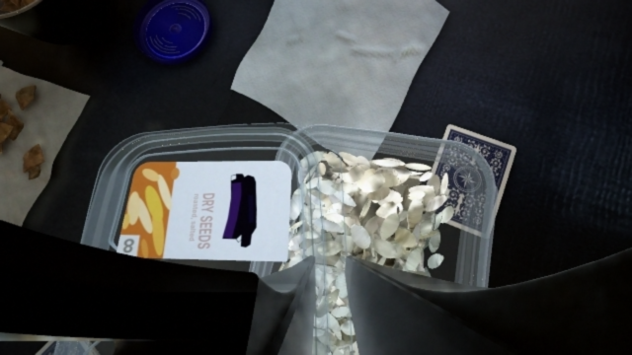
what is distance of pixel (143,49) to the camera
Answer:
approximately 24.0 centimeters
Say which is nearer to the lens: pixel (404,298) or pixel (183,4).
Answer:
pixel (404,298)
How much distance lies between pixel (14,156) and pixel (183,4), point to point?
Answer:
approximately 24.0 centimeters
